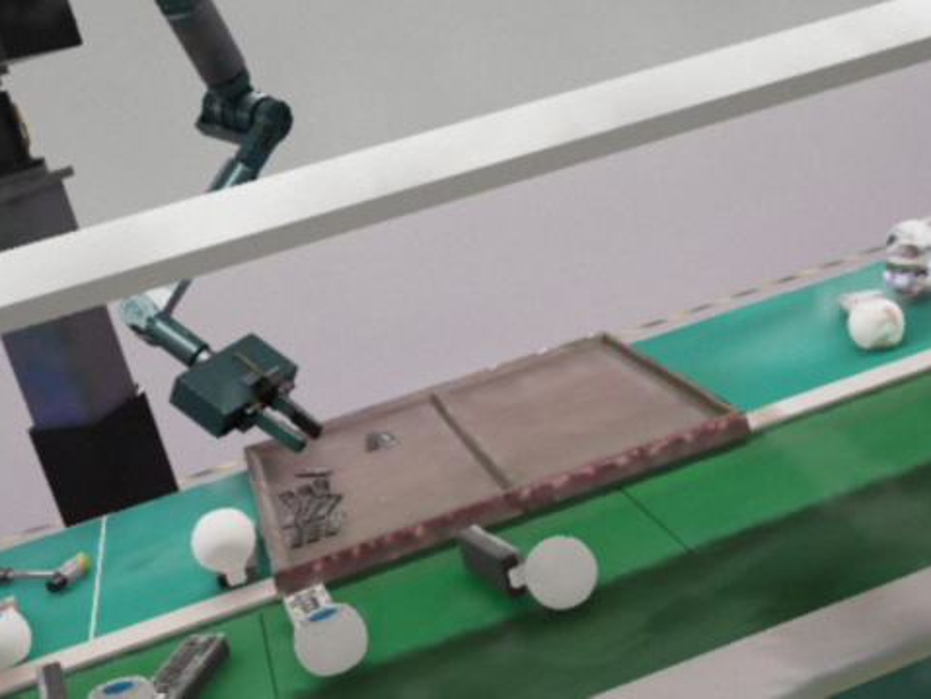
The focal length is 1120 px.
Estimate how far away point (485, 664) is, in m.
0.96
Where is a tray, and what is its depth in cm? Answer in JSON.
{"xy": [400, 501], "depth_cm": 128.8}
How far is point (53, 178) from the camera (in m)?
1.64
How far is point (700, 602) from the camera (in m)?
0.97
